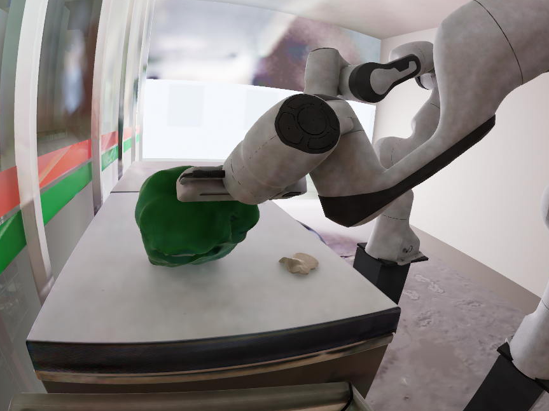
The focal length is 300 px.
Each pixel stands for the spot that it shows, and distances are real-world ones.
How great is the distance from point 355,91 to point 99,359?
0.789m

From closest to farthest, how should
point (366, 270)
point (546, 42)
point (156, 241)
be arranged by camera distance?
point (546, 42) < point (156, 241) < point (366, 270)

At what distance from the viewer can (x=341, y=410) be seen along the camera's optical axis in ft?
1.704

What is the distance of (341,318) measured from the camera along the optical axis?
609mm

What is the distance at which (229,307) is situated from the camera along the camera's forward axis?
0.605m

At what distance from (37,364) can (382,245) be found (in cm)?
96.9

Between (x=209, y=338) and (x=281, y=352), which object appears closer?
(x=209, y=338)

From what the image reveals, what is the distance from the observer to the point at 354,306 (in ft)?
2.154

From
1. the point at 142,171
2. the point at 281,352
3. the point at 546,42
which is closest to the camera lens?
the point at 546,42

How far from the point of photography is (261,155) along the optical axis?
0.322m

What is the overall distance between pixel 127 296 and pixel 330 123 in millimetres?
547

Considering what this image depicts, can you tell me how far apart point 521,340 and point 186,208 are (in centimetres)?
73.9

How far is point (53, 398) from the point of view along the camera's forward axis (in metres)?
0.329

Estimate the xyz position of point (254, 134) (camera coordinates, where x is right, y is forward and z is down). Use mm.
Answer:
(-21, 324, -78)

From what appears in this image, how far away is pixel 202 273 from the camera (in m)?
0.721

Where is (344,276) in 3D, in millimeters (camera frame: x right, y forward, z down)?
(192, 795, 192)

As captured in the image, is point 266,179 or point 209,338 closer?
point 266,179

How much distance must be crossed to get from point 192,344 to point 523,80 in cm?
62.7

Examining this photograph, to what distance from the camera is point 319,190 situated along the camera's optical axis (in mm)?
396

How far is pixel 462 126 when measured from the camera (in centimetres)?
27.3

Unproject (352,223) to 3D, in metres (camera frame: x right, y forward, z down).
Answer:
(0.100, 0.380, 0.022)

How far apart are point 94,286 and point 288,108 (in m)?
0.592

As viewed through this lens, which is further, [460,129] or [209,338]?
[209,338]
